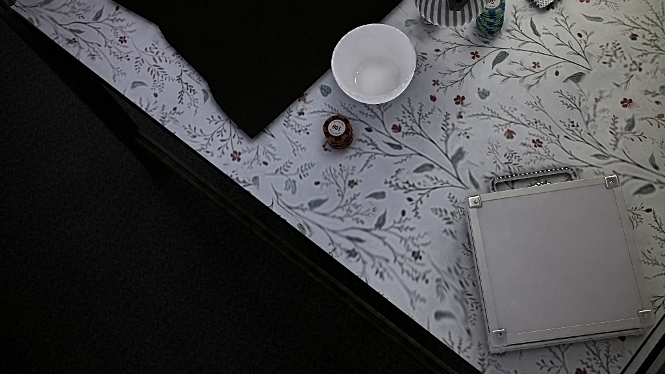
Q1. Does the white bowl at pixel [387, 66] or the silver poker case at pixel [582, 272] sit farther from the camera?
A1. the white bowl

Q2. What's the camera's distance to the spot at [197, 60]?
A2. approximately 1243 mm

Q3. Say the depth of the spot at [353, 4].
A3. approximately 1241 mm

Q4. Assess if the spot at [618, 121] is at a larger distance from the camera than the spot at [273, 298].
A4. no

